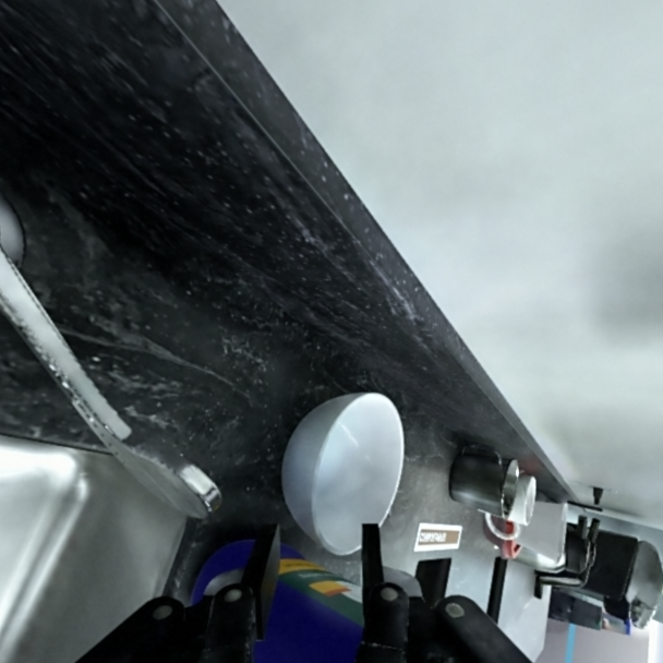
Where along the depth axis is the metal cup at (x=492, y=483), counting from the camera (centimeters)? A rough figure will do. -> 51 cm.
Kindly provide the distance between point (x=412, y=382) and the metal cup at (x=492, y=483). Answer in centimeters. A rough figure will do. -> 26 cm.
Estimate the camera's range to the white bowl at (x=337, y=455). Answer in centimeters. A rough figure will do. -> 32 cm.
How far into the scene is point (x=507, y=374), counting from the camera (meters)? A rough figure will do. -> 0.32 m.
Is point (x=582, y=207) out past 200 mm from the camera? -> No.
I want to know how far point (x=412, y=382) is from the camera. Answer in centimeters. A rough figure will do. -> 36 cm.
